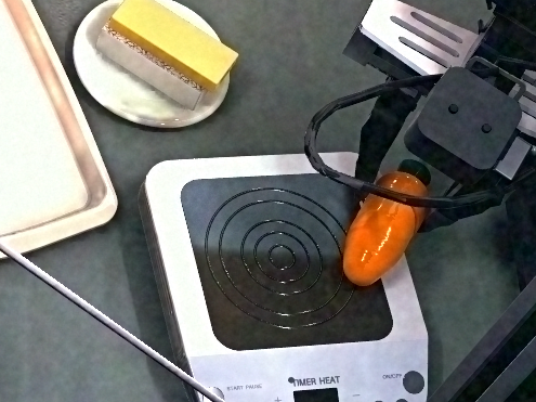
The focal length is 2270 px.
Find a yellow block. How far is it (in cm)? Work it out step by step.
Pixel: (197, 52)
Edge pixels: (119, 5), (227, 74)
Span in pixels = sqrt((227 - 119)^2 + (74 - 5)^2) = 128 px
Real span: about 7.9 cm
Depth = focal length * real span / span in pixels = 2270 * 7.9 / 128 = 140.1 cm
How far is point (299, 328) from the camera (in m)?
1.314
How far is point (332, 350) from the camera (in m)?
1.314
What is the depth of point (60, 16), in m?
1.428
